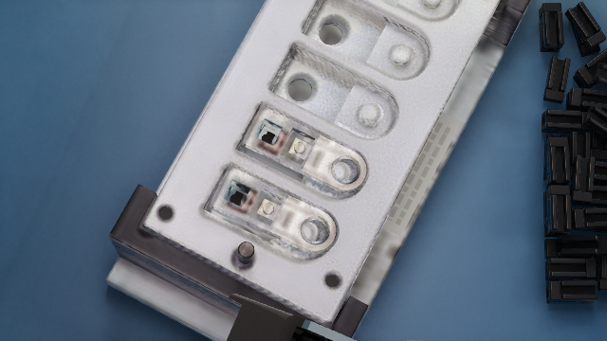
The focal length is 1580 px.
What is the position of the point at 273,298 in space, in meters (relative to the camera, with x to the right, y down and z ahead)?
(-0.011, 0.046, 0.570)

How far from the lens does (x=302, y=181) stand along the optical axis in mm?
579

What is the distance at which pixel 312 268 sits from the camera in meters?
0.559

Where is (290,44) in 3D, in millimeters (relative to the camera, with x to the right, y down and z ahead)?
(-5, -46, 578)

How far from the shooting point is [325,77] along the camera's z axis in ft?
1.946

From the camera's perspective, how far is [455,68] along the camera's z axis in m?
0.578

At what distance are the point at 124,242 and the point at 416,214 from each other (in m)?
0.118

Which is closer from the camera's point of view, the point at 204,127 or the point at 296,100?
the point at 204,127

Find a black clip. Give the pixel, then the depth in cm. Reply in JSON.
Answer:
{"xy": [550, 94], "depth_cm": 62.9}

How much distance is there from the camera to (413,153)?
57.0 centimetres

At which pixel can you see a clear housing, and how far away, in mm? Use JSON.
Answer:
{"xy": [257, 206], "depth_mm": 568}

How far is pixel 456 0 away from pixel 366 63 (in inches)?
1.66

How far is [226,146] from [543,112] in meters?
0.137

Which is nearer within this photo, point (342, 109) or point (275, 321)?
point (275, 321)

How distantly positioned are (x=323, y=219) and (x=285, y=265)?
2.2 centimetres

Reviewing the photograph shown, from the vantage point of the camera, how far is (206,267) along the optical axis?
0.560m

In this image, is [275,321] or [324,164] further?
[324,164]

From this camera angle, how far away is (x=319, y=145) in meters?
0.568

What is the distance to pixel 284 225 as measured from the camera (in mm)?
561
